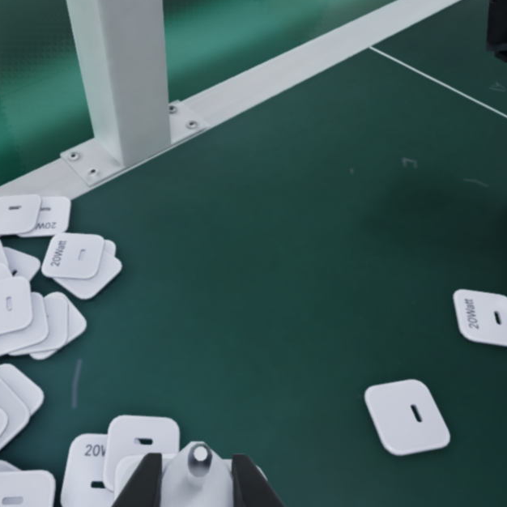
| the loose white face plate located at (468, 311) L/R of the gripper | right |
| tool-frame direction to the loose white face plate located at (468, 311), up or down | down |
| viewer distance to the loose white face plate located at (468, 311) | 26.5 centimetres |
